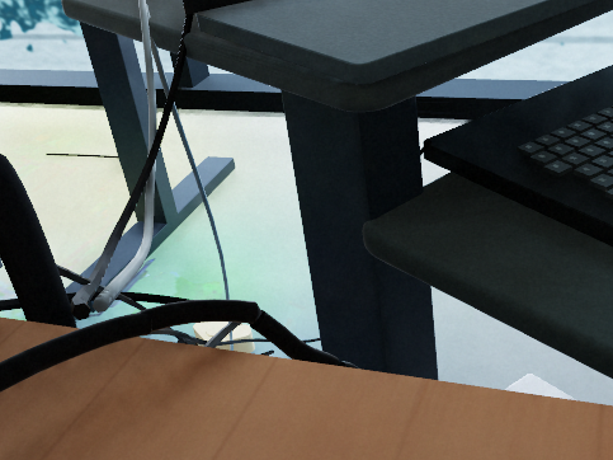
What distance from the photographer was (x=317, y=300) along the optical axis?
705mm

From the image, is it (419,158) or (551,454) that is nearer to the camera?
(551,454)

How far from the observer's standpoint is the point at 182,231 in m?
1.878

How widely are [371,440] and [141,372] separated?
78 millimetres

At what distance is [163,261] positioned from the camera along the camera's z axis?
1.769 m

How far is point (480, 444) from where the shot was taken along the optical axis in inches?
7.46

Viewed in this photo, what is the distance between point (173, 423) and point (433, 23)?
43.5 cm

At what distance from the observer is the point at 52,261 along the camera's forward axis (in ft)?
1.009

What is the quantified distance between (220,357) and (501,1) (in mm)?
465

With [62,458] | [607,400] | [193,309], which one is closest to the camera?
[62,458]

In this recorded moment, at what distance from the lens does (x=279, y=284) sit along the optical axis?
5.321ft

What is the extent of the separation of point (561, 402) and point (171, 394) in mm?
111

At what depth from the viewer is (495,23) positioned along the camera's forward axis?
1.852 ft

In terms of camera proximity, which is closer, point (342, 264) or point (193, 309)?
point (193, 309)

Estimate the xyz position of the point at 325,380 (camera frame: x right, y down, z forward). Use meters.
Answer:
(0.006, 0.044, 0.219)

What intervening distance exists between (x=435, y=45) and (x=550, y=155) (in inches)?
5.78

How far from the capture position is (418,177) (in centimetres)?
61.8

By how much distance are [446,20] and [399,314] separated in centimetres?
24.5

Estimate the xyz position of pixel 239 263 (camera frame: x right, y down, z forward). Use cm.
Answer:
(-14.9, 7.6, 171.5)

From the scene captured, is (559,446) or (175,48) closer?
(559,446)

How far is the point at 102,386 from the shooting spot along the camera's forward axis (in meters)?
0.231

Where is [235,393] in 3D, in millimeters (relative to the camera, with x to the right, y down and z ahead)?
(-20, 47, 220)

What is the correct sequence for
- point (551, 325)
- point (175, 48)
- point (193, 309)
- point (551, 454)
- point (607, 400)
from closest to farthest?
point (551, 454) < point (193, 309) < point (551, 325) < point (175, 48) < point (607, 400)
